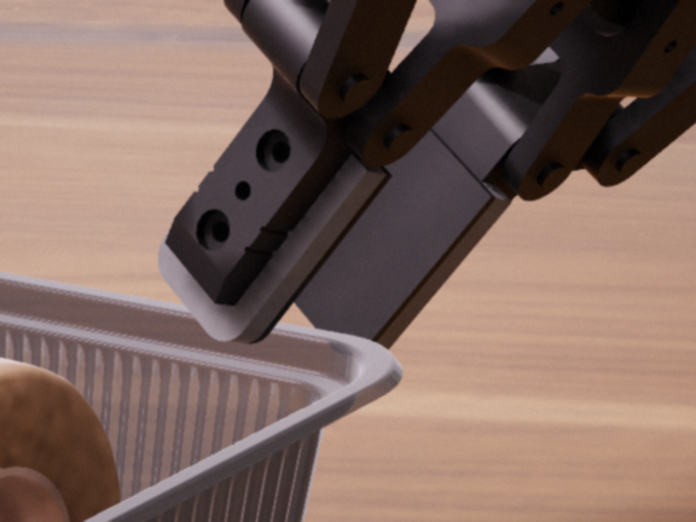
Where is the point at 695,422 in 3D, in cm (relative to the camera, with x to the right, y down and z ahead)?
(6.7, 3.1, 54.0)

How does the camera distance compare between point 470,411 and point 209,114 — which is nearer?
point 470,411

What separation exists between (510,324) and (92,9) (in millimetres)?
279

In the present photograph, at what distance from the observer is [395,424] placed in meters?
0.540

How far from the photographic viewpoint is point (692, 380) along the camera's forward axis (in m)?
0.560

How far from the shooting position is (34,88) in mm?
753

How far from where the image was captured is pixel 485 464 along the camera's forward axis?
522 millimetres

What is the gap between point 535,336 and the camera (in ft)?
1.910

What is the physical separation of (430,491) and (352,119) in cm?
11.8

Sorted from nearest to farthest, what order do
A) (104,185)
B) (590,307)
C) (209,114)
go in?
1. (590,307)
2. (104,185)
3. (209,114)

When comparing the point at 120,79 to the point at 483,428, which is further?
the point at 120,79

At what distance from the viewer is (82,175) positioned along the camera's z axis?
684mm

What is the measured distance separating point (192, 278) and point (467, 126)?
0.172 ft

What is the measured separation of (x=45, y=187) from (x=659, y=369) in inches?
7.04

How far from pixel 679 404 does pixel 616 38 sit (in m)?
0.132

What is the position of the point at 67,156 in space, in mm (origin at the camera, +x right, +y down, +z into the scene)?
(-70, -26, 698)

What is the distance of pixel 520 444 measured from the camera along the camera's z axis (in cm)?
53.1

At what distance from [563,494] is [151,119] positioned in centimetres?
24.8

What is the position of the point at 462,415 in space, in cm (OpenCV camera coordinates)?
(2.2, 3.0, 54.4)

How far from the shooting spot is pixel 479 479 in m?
0.516

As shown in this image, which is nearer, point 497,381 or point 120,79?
point 497,381

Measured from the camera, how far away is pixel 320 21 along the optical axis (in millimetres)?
398

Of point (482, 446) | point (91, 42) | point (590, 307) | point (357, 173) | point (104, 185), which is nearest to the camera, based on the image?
point (357, 173)
